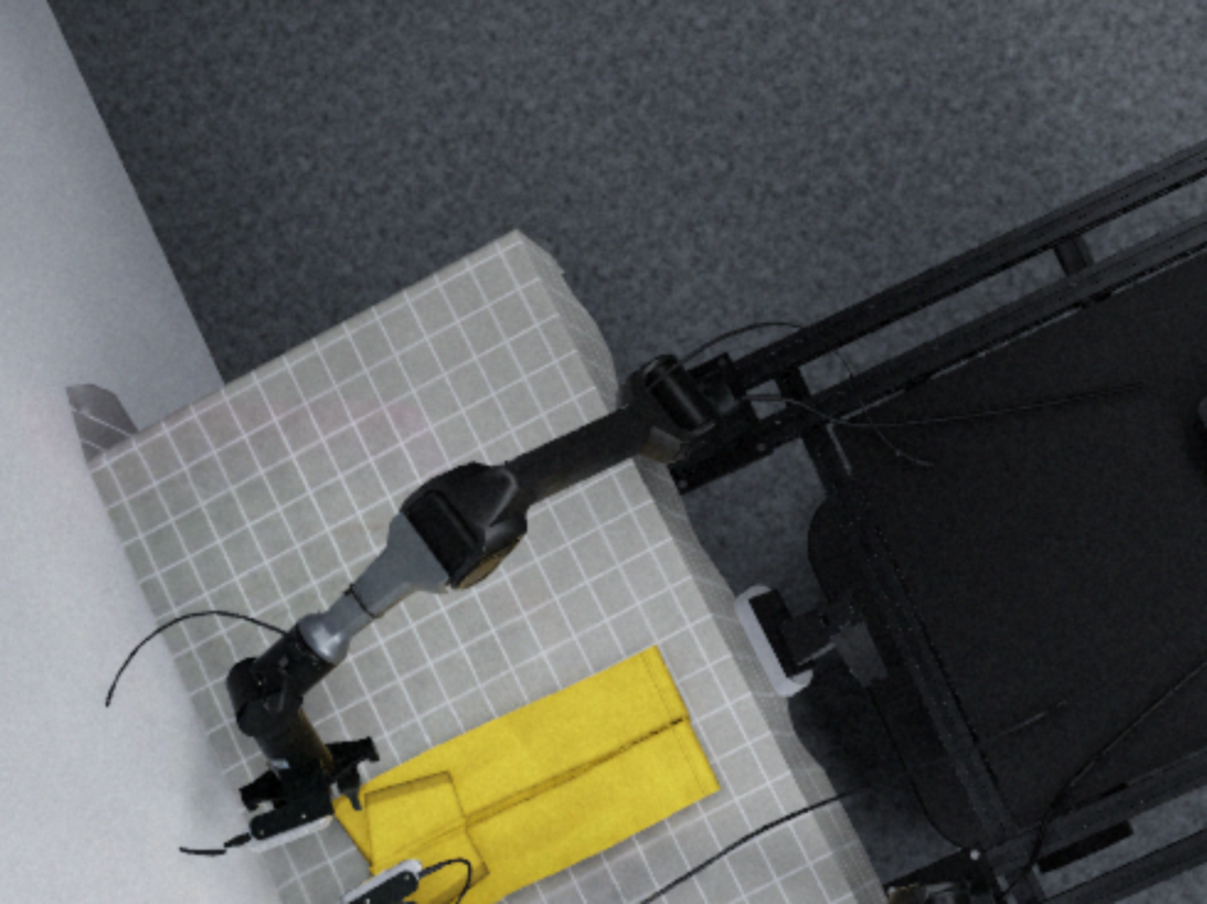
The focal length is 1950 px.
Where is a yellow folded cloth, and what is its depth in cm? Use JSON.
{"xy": [560, 804], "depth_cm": 209.2}
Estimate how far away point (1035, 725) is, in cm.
206.5
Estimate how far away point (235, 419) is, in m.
2.199
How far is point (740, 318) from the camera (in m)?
2.909
